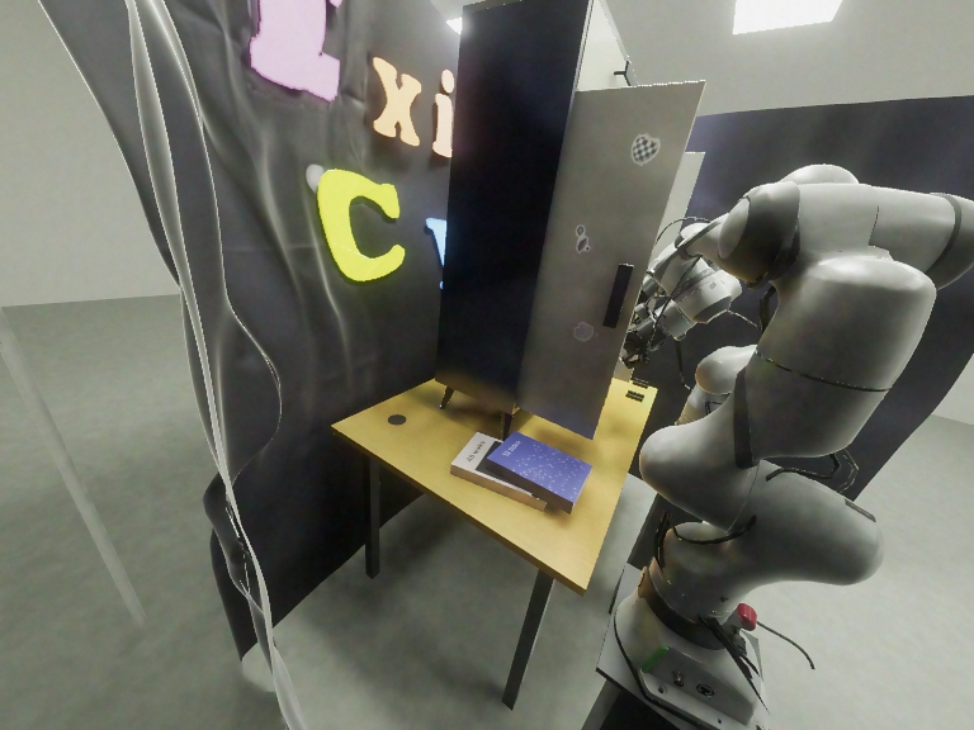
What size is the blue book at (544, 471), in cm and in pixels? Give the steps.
Actual span ≈ 24.3 cm
Opposite edges: (497, 448), (581, 490)
Span in pixels = √((581 - 497)² + (490 - 448)²) = 94 px
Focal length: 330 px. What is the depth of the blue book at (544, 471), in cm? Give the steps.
Distance from the camera = focal length × actual span / span in pixels = 330 × 24.3 / 94 = 85.3 cm
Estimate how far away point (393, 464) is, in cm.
89.9
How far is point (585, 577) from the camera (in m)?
0.67
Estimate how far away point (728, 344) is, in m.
1.70
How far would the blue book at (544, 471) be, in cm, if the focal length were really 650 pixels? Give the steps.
Distance from the camera = focal length × actual span / span in pixels = 650 × 24.3 / 94 = 168.0 cm
